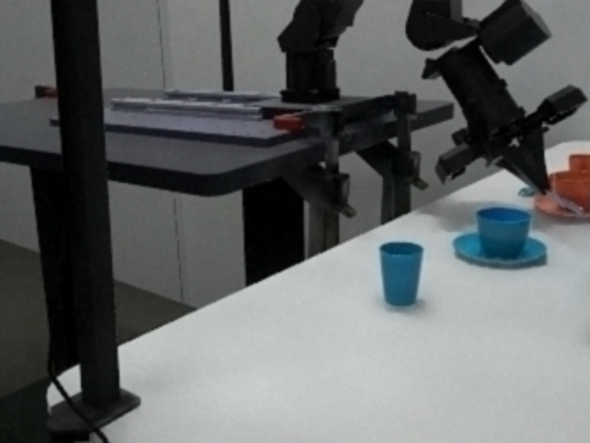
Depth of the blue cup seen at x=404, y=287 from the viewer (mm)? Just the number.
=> 676
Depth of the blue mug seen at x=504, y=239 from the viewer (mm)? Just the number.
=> 785
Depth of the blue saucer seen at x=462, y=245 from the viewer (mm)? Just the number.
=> 837
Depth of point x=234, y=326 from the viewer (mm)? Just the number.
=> 648
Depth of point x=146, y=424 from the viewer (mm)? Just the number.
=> 495
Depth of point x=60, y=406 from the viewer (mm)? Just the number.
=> 510
